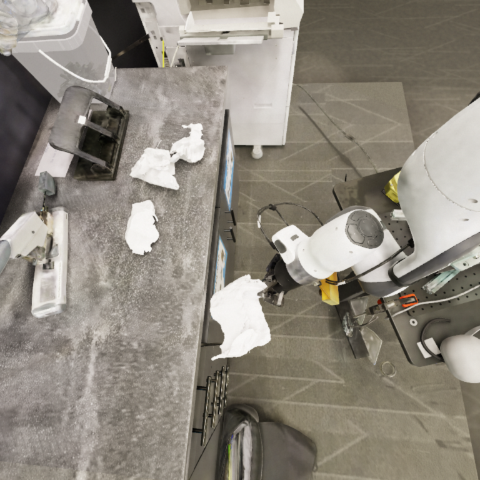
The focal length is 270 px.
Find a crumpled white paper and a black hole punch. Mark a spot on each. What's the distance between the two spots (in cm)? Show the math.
Crumpled white paper: pixel (236, 325), depth ≈ 70.1 cm
Black hole punch: pixel (100, 165), depth ≈ 77.1 cm
Gap in the image plane ≈ 58.8 cm
Depth gap = 77.1 − 70.1 = 7.0 cm
Straight-line distance = √(gap in the image plane² + depth gap²) = √(58.8² + 7.0²) = 59.2 cm
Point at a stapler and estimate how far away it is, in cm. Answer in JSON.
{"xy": [42, 249], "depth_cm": 69.1}
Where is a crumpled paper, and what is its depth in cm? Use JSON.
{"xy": [143, 220], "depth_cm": 71.6}
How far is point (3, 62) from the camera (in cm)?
78.6
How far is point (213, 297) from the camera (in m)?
0.743
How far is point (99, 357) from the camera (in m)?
0.643
